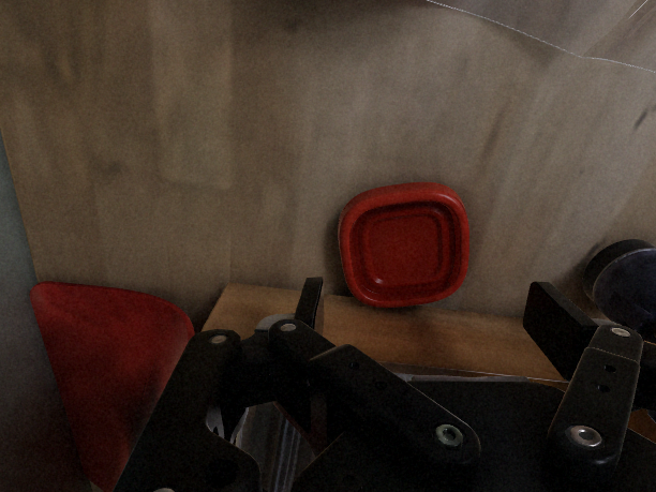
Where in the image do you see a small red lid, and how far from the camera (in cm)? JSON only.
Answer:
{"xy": [423, 254], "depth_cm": 20.2}

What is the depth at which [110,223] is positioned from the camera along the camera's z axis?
211 millimetres

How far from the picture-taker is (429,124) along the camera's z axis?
0.587 ft

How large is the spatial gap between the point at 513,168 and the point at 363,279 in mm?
94

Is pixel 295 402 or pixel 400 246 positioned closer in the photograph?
pixel 295 402

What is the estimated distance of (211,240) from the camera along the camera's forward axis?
21.2 cm

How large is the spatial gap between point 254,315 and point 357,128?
105 mm

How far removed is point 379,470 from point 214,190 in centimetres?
16.2

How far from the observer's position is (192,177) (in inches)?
7.77

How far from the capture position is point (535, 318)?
0.146 meters

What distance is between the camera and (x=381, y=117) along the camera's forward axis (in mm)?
179

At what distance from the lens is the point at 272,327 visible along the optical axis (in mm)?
112

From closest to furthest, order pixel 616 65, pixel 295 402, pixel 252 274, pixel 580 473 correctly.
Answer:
pixel 580 473 → pixel 295 402 → pixel 616 65 → pixel 252 274

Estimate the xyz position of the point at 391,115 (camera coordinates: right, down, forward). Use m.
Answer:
(0.030, -0.060, 0.178)

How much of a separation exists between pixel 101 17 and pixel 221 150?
66 millimetres

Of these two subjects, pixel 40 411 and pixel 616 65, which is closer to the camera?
pixel 616 65

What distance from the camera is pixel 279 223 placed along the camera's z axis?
0.674ft

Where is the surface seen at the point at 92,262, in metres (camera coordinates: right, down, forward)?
(-0.128, 0.009, 0.222)
